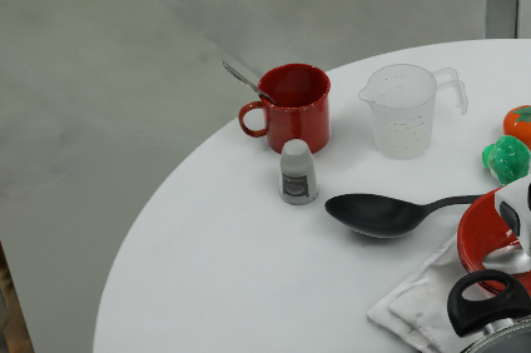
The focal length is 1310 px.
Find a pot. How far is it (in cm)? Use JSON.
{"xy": [499, 308], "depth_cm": 122.8}
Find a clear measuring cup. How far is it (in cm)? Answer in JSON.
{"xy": [408, 114], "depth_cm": 149.1}
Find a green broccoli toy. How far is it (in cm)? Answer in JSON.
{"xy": [511, 167], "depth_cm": 148.3}
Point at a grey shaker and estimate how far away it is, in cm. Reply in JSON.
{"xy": [297, 182], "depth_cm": 147.2}
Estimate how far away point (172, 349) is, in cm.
134.0
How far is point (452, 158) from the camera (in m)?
1.544
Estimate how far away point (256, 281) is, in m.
1.408
